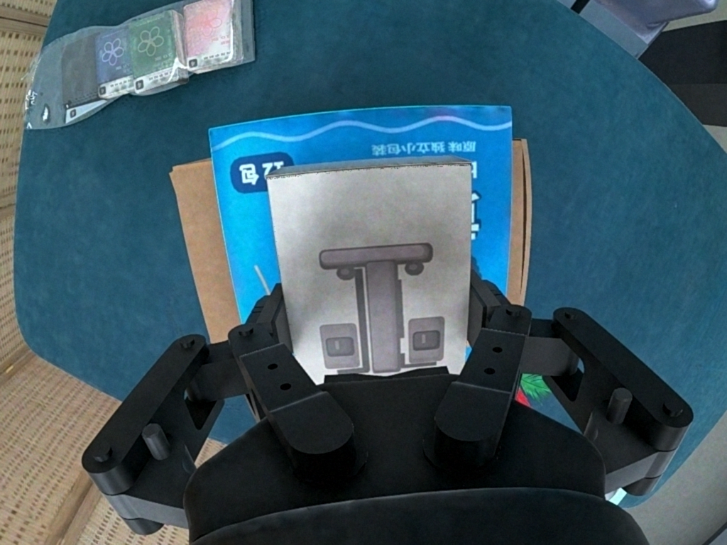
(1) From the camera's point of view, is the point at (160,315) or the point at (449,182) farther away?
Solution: The point at (160,315)
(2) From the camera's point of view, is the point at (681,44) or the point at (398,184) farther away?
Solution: The point at (681,44)
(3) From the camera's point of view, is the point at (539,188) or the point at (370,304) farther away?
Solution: The point at (539,188)
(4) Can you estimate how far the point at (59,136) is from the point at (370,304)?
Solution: About 18.0 inches
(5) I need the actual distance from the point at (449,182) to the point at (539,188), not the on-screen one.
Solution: About 12.1 inches
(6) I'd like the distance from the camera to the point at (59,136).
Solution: About 13.2 inches
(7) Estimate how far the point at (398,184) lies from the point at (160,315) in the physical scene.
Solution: About 16.0 inches
